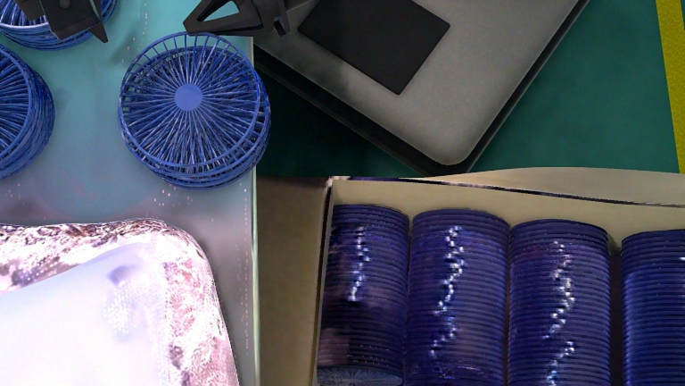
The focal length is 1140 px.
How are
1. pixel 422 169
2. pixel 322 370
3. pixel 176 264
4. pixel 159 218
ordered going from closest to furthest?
pixel 176 264
pixel 159 218
pixel 322 370
pixel 422 169

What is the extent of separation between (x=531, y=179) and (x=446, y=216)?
5.22 inches

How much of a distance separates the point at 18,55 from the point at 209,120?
0.214 m

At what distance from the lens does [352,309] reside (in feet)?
5.277

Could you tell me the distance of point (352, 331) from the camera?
1.603m

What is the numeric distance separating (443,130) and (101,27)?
77.3 centimetres

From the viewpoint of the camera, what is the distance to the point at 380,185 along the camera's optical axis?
158.8 cm

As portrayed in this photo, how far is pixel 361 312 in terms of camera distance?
5.283 ft

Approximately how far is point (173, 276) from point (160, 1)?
0.336 metres

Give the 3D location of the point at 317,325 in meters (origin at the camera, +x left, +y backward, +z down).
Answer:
(0.032, -1.504, 0.174)

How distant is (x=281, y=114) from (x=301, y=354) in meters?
0.619

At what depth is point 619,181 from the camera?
1.650 m

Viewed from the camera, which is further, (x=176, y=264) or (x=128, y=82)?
(x=128, y=82)

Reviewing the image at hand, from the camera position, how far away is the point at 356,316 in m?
1.609

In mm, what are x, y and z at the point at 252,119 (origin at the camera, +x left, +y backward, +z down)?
(91, -1167, -75)

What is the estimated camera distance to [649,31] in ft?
6.716

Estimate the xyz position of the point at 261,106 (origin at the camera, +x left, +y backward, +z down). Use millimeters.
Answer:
(85, -1207, -91)

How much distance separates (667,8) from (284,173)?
754mm

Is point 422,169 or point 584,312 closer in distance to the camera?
point 584,312

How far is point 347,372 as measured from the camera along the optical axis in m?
1.606

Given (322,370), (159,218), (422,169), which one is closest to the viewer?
(159,218)

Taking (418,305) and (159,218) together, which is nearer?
(159,218)

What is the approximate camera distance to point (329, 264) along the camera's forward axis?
1642mm
